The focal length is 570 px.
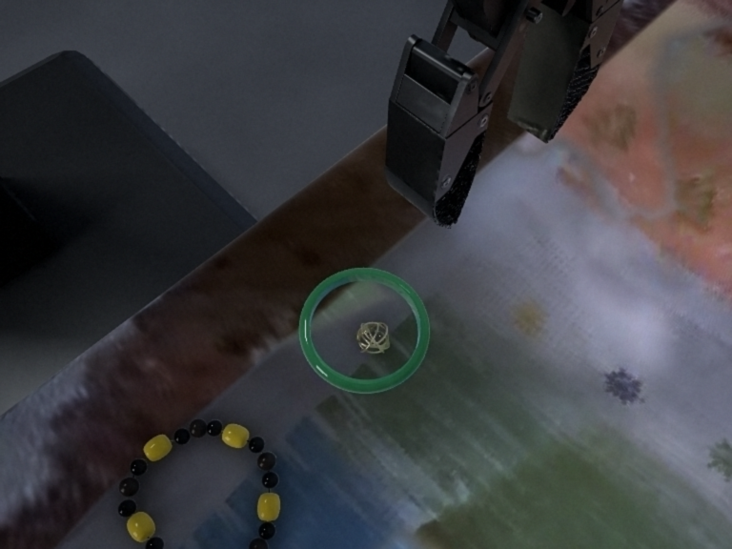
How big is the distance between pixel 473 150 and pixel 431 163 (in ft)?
0.080

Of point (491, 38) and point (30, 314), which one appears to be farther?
point (30, 314)

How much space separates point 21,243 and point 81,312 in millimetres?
104

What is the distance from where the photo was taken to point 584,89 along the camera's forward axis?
25.7cm

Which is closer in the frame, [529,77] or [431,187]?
[431,187]

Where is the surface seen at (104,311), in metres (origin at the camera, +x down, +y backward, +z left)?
(0.043, -0.660, 0.304)

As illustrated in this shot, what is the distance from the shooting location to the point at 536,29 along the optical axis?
23.1 centimetres

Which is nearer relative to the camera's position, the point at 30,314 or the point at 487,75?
the point at 487,75

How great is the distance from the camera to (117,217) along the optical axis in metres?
0.722

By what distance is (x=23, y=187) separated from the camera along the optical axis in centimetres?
74.5

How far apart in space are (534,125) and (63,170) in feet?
2.268

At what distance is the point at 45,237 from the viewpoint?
68.0 centimetres

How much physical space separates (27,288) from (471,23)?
66.7 centimetres

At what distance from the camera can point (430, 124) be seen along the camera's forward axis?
0.186m

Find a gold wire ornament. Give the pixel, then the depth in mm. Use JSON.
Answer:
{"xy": [365, 326], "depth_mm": 332}

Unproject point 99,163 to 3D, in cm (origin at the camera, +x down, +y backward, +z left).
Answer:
(-15.0, -76.4, 35.9)

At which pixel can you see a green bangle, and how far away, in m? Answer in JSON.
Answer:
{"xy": [313, 298], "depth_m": 0.336}

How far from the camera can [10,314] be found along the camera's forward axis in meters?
0.658

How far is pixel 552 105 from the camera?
25.4 centimetres
